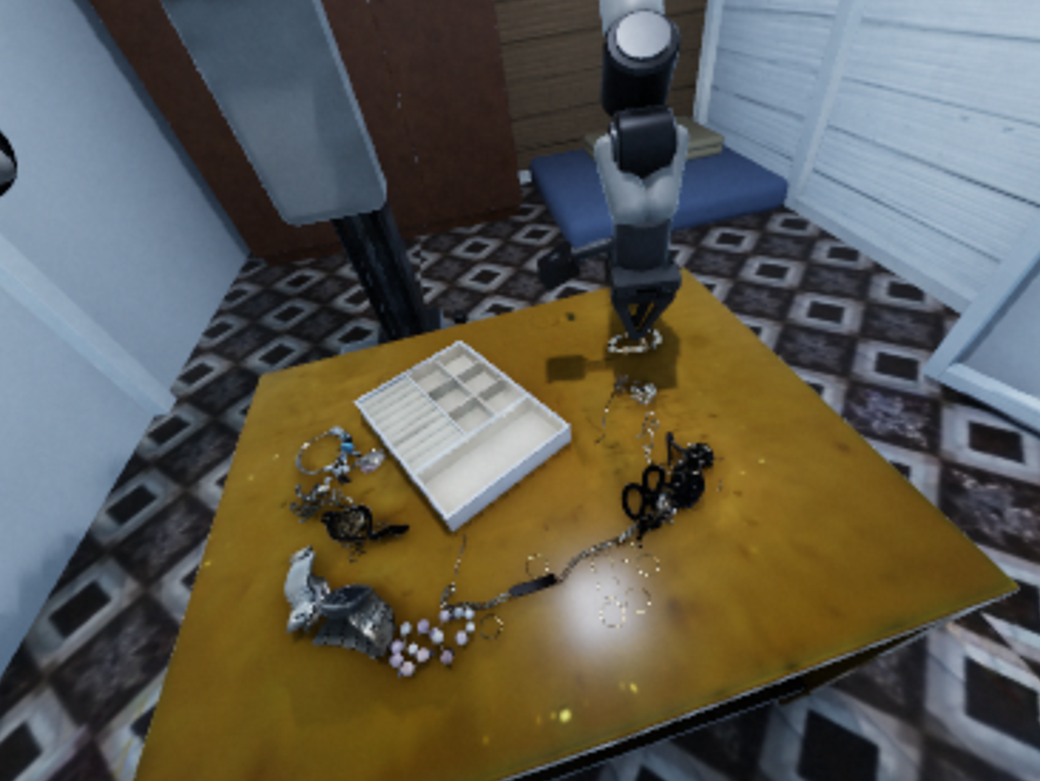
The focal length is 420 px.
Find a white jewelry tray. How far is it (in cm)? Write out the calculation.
Pixel: (473, 458)
Edges: (403, 467), (513, 381)
Size in pixels = √((513 − 403)² + (467 − 381)²) = 140 px
True size ≈ 15.7 cm
Depth = focal length × true size ÷ size in pixels = 420 × 15.7 ÷ 140 = 47.1 cm
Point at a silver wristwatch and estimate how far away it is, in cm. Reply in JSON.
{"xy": [365, 612], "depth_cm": 33.9}
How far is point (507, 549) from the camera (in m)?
0.384
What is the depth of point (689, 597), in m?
0.338
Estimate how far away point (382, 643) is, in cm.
32.8
